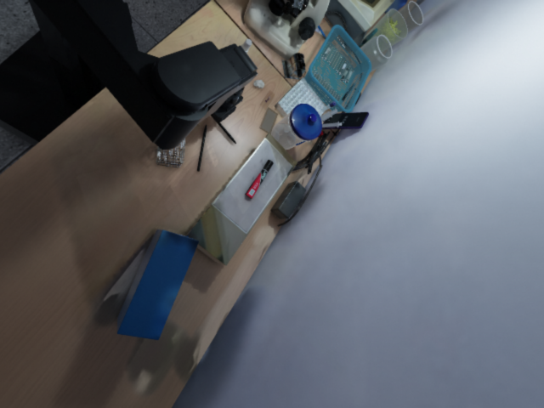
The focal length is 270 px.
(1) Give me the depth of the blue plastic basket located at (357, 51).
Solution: 1091mm.
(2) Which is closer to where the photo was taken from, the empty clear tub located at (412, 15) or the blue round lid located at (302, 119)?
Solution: The blue round lid.
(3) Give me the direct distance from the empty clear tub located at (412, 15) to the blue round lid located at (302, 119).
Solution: 913mm.
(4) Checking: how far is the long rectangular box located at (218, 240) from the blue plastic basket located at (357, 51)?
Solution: 953mm.
